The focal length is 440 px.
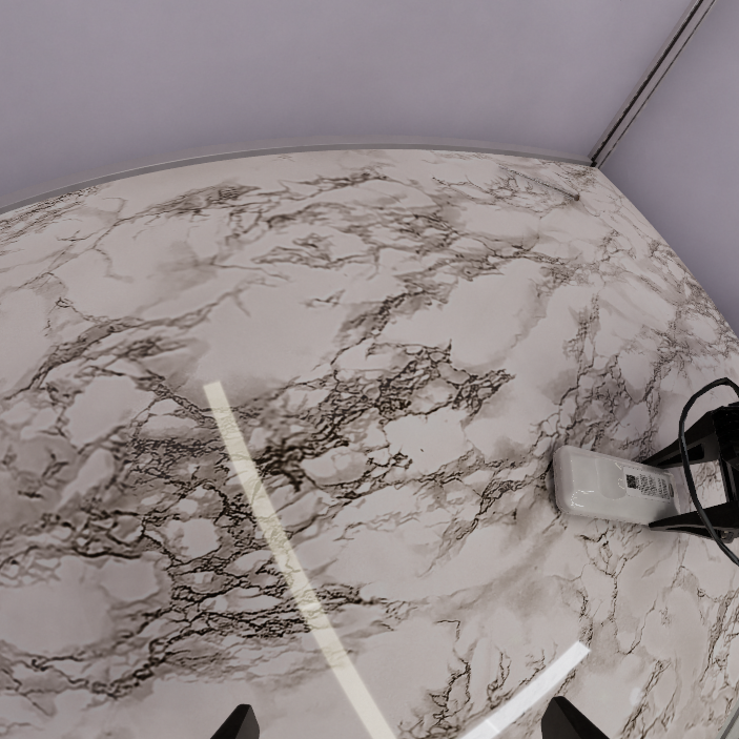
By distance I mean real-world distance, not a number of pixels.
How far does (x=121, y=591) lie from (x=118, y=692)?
55 mm

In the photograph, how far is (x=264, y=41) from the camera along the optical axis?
0.348 metres

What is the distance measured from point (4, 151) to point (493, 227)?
509mm

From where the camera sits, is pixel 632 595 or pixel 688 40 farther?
pixel 688 40

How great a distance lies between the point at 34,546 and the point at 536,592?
30.4 centimetres

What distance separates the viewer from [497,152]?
2.034ft

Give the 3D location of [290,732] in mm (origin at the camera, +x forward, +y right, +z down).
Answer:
(168, -41, 181)

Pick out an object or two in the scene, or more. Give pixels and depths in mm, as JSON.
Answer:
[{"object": "white rounded rectangular case", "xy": [577, 492], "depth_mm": 273}]

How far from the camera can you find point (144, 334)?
0.888 ft

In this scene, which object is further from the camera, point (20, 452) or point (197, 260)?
point (197, 260)

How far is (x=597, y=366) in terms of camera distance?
38.3 cm

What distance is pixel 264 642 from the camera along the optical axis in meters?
0.192

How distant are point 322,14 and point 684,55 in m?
0.669

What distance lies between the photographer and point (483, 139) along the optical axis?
0.612 meters

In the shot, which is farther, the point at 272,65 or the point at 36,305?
the point at 272,65

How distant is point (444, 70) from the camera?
1.544ft

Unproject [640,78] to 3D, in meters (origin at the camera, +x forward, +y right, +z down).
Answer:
(0.592, 0.491, -0.553)

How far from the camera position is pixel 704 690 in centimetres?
22.5
